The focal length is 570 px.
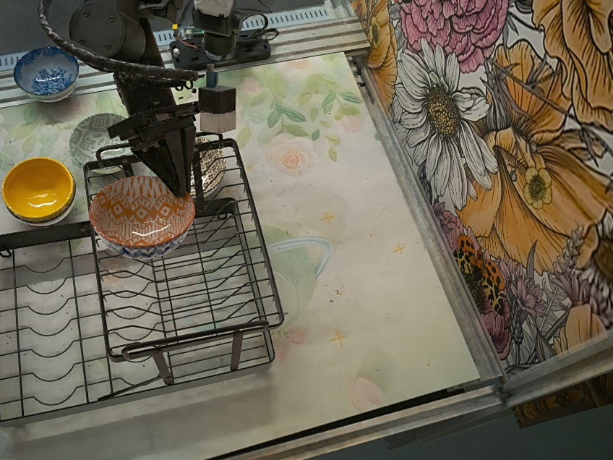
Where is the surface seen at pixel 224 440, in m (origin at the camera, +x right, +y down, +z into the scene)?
(-0.121, 0.310, 0.831)

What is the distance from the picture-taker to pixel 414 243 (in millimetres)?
1016

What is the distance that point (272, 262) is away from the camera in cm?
96.5

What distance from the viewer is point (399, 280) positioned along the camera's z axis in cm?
98.1

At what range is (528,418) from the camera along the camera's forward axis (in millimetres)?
946

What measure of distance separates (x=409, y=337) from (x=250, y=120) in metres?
0.495

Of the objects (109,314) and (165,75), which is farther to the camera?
(109,314)

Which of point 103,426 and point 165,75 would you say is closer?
point 165,75

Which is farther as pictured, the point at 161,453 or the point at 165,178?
the point at 161,453

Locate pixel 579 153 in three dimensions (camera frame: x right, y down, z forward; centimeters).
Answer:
(32.5, -9.1, 70.9)

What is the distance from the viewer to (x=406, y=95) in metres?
1.103

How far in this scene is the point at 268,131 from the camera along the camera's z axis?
3.547 feet

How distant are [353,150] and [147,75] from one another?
0.610 m

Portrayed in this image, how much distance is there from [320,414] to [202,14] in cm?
70.4

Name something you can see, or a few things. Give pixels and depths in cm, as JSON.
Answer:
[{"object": "yellow bowl", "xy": [52, 184], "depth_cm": 93.9}, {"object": "patterned bowl", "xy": [161, 222], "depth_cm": 67.8}]

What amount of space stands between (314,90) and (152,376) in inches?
24.81

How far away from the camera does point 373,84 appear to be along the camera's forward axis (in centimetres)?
123.7

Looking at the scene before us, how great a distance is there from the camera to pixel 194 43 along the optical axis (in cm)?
113.6
